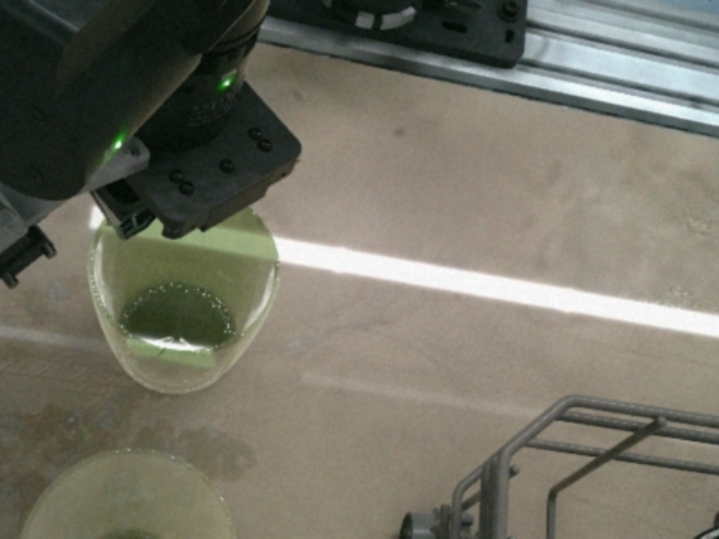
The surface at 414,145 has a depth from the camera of 63 cm.
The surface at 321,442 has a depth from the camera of 55 cm.
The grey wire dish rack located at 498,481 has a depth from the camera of 40 cm.
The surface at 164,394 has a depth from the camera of 54 cm.
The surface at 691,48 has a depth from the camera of 71 cm.
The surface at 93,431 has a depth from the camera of 53 cm.
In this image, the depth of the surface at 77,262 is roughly 56 cm.
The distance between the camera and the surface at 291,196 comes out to 60 cm.
